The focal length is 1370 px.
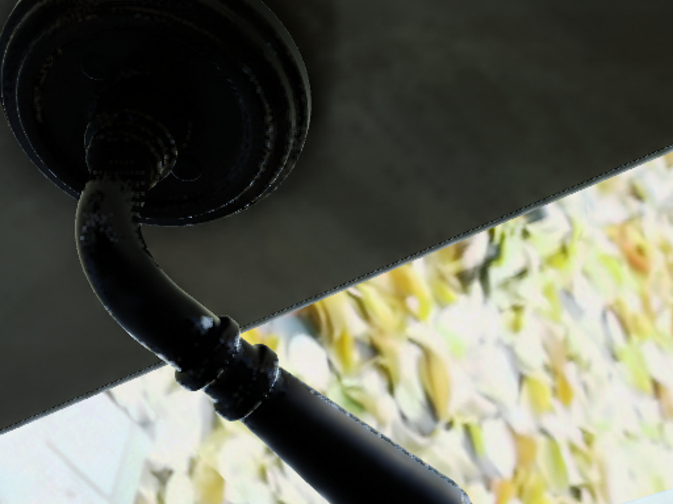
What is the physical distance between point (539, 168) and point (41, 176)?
0.371 ft

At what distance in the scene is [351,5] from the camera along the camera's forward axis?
0.905 ft

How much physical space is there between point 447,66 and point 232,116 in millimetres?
45

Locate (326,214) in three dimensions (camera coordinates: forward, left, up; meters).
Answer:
(0.312, 0.002, 0.009)

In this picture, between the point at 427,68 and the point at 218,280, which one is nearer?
the point at 427,68

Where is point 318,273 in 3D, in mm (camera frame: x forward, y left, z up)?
(324, 4, -5)

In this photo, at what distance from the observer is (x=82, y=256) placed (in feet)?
0.83

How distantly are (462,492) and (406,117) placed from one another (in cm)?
7.9

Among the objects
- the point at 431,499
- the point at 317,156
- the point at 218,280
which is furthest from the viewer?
the point at 218,280

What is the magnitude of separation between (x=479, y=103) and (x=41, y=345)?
136 mm

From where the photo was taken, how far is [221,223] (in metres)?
0.32

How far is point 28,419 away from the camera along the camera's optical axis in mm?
375

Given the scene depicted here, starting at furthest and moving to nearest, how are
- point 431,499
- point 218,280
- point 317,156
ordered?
1. point 218,280
2. point 317,156
3. point 431,499

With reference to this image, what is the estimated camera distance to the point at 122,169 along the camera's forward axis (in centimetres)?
26.4

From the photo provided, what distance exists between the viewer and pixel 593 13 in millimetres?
271

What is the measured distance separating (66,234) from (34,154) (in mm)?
33

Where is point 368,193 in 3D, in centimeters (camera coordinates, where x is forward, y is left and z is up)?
(30.6, -0.7, 1.3)

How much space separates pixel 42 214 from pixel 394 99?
3.60 inches

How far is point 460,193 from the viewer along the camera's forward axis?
0.995 feet

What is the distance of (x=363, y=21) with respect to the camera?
0.911ft

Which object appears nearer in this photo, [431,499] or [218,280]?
[431,499]

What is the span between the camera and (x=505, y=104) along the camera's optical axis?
0.941 feet
